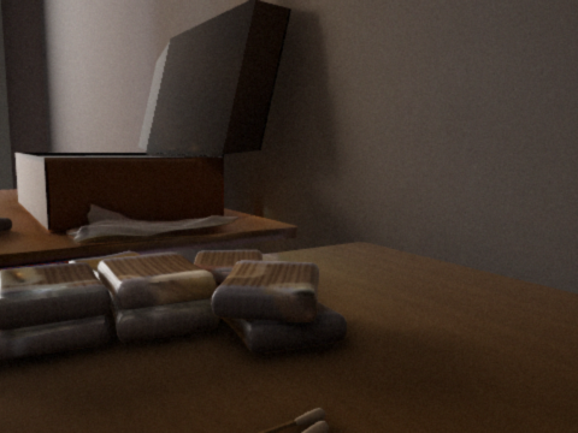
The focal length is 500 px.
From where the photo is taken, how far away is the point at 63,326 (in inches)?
9.71

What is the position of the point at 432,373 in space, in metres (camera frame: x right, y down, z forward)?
(0.067, 0.073, 0.234)

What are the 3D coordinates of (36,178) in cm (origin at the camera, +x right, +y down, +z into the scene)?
(-33.0, -5.0, 65.7)

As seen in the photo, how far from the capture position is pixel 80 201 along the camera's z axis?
2.027 ft

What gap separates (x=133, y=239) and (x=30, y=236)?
12.4 cm

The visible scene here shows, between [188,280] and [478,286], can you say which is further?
[478,286]

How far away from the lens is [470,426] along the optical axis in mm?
190

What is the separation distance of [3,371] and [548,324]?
29.6 centimetres

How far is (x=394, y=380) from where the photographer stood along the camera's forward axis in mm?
226

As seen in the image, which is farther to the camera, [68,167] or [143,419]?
[68,167]

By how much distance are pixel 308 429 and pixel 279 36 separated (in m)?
0.578

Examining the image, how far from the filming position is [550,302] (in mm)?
344

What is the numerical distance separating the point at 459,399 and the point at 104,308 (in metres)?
0.175

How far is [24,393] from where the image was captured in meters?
0.211

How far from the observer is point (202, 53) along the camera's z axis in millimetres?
847

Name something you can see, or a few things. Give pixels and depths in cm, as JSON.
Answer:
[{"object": "filled bag", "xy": [42, 285], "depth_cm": 26.1}, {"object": "open cardboard box", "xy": [195, 135], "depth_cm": 81.0}]

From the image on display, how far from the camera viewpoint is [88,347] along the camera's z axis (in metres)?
0.253

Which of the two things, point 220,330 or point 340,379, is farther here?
point 220,330
